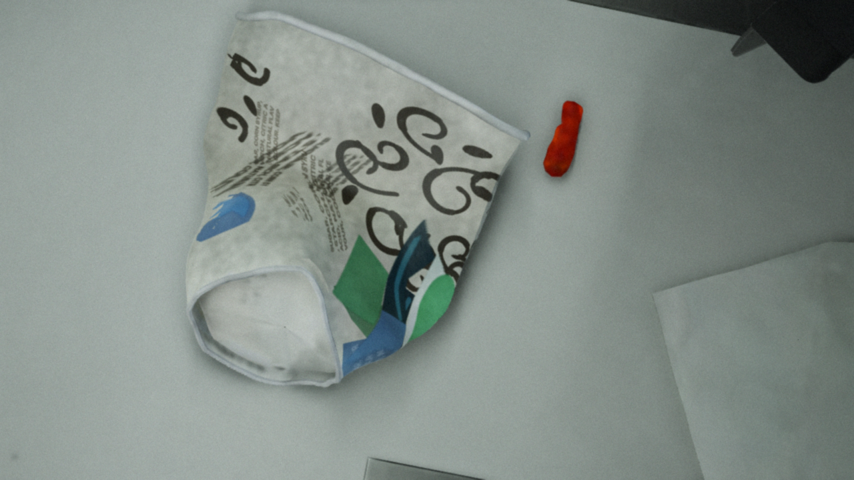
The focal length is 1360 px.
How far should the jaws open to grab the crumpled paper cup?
93 mm.
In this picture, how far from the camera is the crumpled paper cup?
448 mm.
